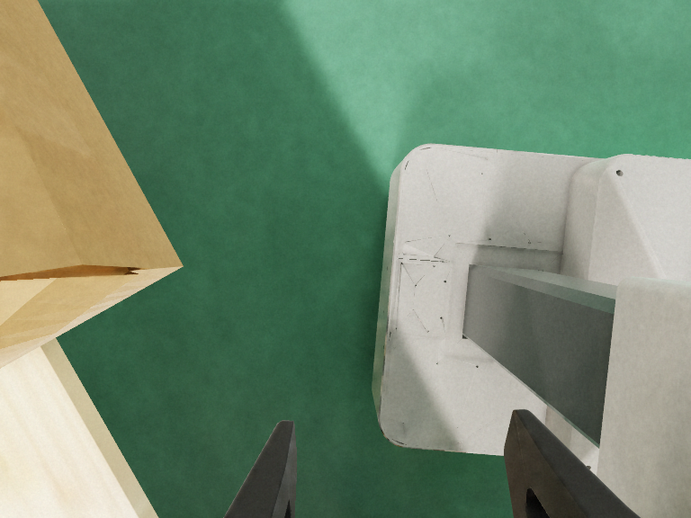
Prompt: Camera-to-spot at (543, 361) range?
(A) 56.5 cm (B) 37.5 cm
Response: A

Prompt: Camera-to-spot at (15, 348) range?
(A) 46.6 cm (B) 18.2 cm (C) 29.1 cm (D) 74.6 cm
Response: C

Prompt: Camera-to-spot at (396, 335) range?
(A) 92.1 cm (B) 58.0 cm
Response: A

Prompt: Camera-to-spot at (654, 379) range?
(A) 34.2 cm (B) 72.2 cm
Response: A

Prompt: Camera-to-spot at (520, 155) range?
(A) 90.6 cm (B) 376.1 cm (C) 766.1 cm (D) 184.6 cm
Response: A

